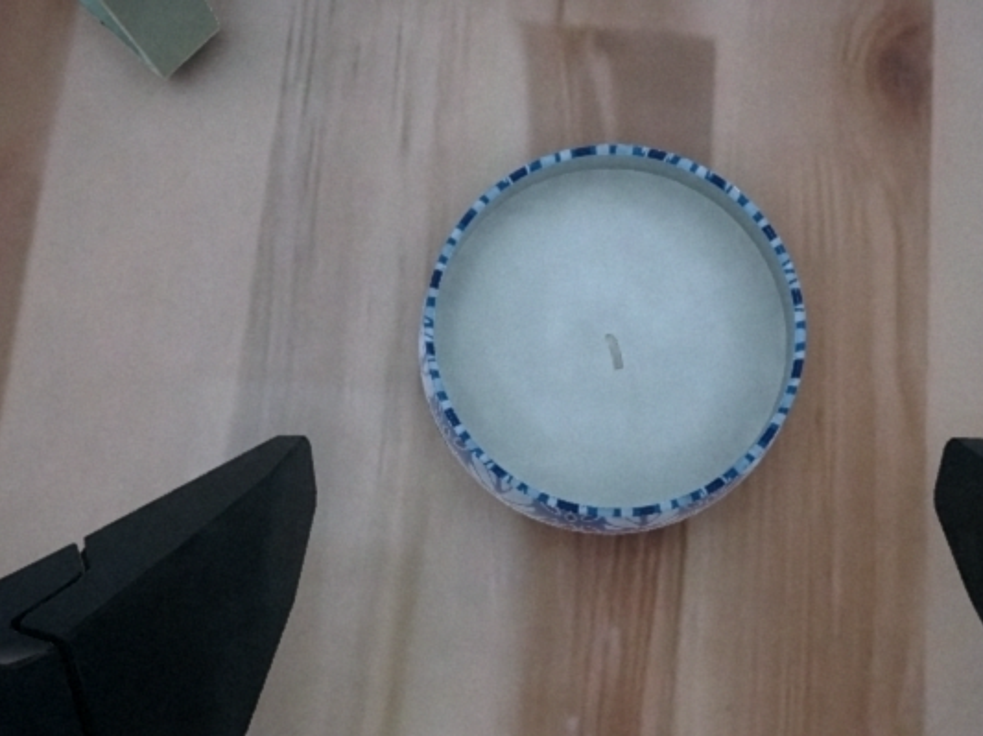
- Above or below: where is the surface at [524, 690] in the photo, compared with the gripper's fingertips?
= Below.
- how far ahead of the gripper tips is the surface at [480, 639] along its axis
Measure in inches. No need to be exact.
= 1
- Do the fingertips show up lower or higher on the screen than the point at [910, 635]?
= Higher.
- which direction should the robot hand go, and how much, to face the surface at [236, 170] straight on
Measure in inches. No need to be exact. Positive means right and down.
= [-3, -1]
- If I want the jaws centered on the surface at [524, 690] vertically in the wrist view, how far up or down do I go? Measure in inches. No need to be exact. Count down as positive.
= 2
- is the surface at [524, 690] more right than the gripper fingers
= No.
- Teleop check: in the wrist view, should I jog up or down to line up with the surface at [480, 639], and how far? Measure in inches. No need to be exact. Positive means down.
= 2
